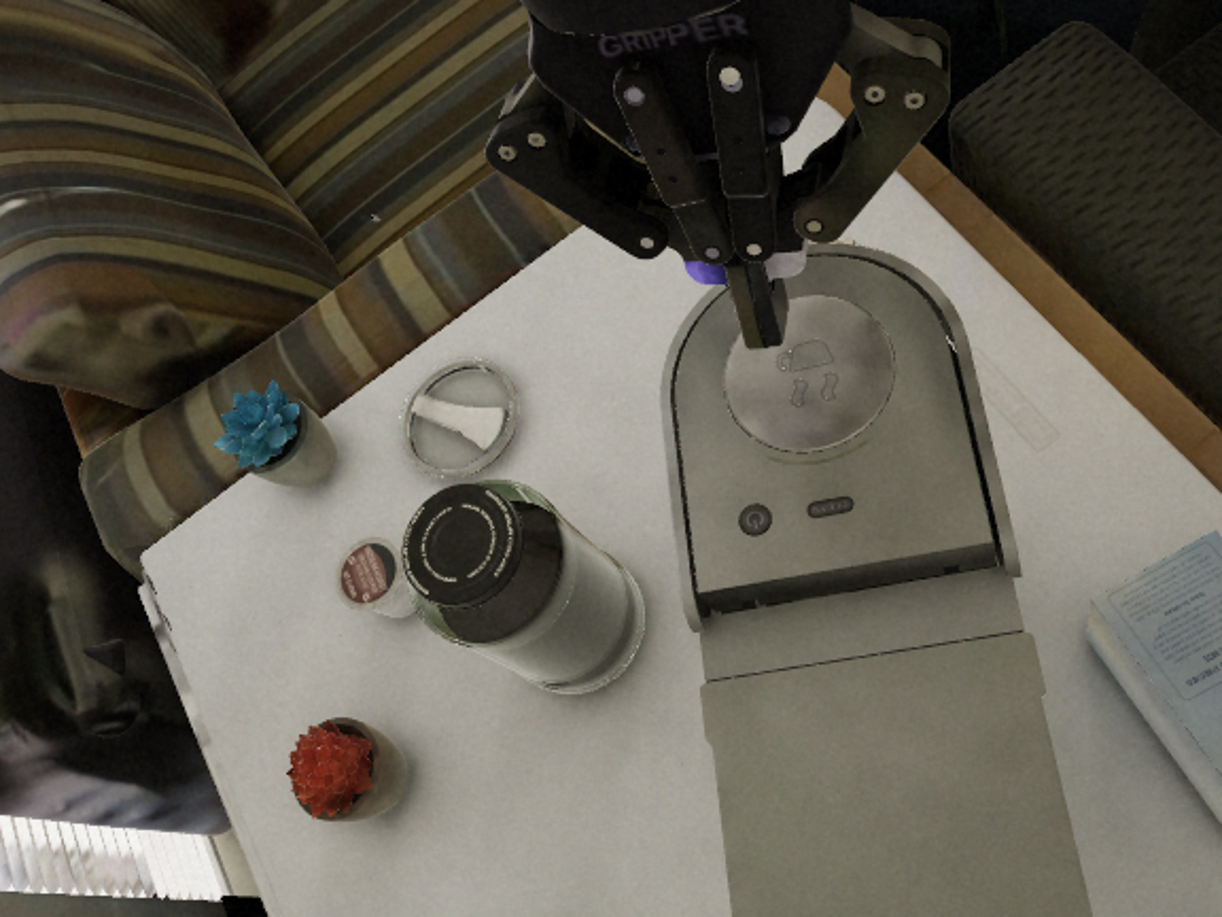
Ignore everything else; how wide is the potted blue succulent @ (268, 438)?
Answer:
82 mm
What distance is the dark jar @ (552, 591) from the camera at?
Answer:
592 mm
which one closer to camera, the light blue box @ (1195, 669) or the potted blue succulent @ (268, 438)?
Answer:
the light blue box
